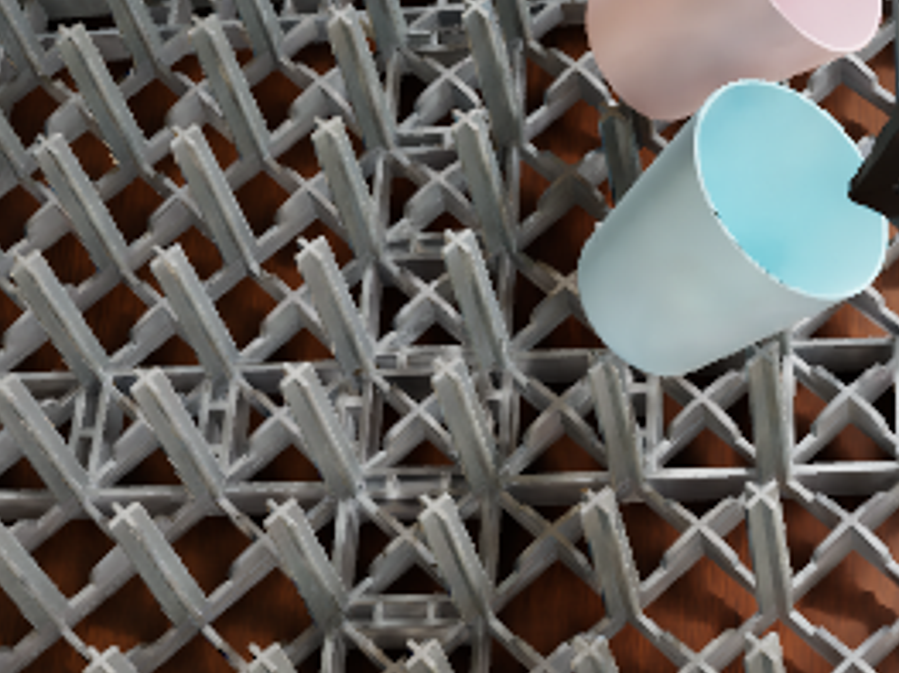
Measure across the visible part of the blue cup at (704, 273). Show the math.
Physical size ≈ 10.2 cm
Endpoints: (620, 358), (845, 133)
Apparent size = sqrt((845 - 620)^2 + (358 - 133)^2) = 318 px
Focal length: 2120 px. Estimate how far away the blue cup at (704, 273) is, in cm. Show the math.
Distance = focal length * physical size / apparent size = 2120 * 10.2 / 318 = 68.0 cm
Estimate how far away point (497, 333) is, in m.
0.780
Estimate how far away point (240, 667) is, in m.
0.749
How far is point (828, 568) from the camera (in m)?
0.751
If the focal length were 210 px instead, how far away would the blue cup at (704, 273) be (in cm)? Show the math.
Distance = focal length * physical size / apparent size = 210 * 10.2 / 318 = 6.7 cm
